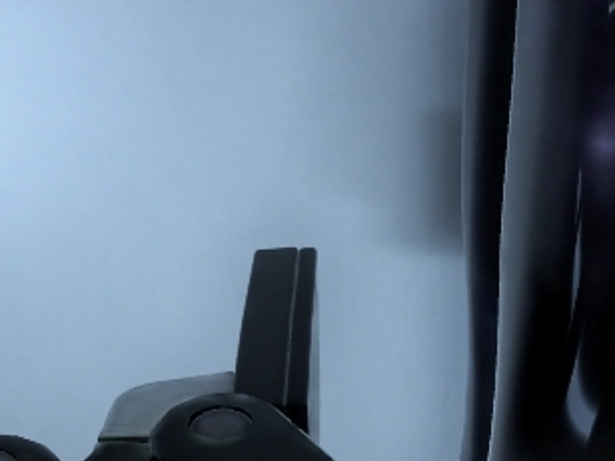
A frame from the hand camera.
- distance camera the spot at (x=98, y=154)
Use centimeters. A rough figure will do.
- Approximately 19cm
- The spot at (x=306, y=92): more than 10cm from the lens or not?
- Yes
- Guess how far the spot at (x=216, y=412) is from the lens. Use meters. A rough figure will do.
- Approximately 0.12m
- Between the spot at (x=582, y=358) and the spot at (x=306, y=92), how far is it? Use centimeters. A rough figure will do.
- Approximately 6cm
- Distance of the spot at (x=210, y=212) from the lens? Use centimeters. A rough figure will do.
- Approximately 19cm
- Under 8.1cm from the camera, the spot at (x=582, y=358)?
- No
